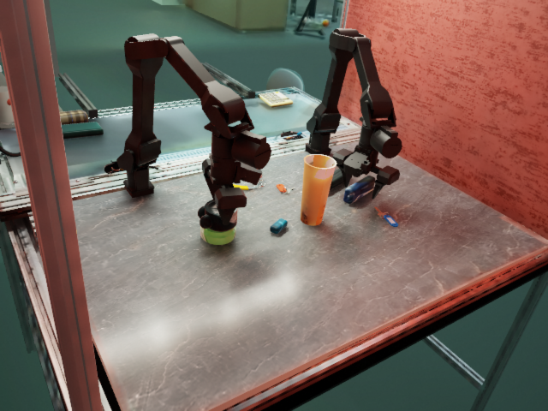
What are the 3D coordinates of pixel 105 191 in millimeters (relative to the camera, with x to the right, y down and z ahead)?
(-446, -37, 1252)

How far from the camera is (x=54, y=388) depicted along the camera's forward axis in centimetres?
142.8

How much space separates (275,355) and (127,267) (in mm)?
378

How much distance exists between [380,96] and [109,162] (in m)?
0.789

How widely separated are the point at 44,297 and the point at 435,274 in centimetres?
84.3

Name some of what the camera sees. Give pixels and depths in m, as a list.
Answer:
- round tin (209,236): 1.083 m
- tall cup (314,195): 1.147 m
- cream calculator (279,98): 1.958 m
- blue stapler (349,197): 1.291 m
- green pencil case (72,128): 1.499 m

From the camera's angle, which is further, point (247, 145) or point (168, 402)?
point (247, 145)

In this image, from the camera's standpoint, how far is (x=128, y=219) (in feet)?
3.769

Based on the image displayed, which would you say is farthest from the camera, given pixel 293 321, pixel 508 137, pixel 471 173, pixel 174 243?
pixel 471 173

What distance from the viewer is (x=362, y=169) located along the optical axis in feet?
4.000

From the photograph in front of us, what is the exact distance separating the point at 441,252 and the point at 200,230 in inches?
22.96

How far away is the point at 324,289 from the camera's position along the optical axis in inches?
39.08

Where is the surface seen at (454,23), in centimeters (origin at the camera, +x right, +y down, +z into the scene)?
(53.3, -53.8, 139.7)

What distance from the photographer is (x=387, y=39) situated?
1.621m

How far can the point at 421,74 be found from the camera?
5.028 feet

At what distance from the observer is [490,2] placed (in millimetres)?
1292

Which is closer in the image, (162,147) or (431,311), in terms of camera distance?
(431,311)

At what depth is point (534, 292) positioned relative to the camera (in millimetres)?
1347
